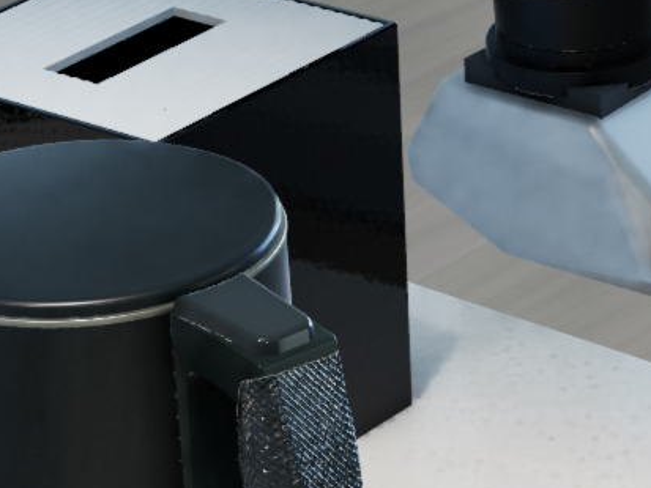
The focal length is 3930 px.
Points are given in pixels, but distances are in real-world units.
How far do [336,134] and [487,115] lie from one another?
48.4 centimetres

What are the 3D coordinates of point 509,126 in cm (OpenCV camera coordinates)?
(8.6, -5.5, 183.7)

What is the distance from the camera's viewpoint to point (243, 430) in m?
1.101

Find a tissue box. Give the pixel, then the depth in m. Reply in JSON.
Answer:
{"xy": [14, 52], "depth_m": 1.372}

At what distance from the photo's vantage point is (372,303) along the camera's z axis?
55.44 inches

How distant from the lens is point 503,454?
4.617 ft

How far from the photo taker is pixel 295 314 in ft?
3.639

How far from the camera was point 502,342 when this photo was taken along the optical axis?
1.489 m

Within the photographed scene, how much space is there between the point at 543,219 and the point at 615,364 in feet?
1.230

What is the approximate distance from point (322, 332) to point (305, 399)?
0.81 inches

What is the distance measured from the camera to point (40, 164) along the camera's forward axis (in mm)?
1204

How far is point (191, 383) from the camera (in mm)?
1131

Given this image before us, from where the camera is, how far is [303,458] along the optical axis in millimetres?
1101

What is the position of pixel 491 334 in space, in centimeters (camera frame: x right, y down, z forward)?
(6.3, 3.5, 149.6)
